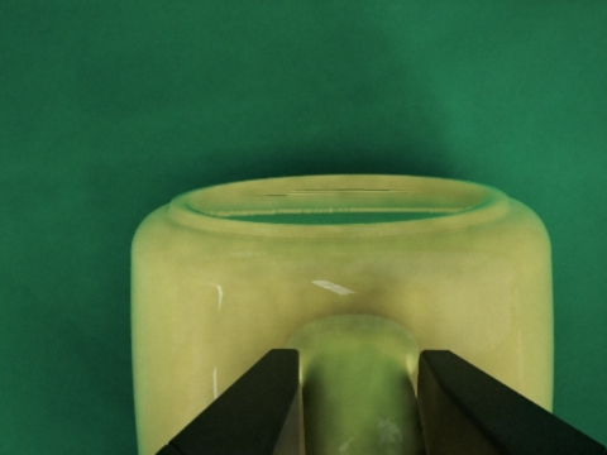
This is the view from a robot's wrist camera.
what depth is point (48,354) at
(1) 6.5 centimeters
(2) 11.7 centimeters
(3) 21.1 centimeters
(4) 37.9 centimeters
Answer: 3
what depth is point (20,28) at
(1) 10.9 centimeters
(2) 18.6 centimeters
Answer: 2
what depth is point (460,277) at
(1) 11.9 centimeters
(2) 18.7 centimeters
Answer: 1
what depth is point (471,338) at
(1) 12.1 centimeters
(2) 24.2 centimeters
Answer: 1
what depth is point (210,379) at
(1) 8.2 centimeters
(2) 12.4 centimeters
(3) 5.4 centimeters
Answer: 2
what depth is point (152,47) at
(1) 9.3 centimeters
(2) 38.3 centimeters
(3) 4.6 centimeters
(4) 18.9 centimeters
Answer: 4
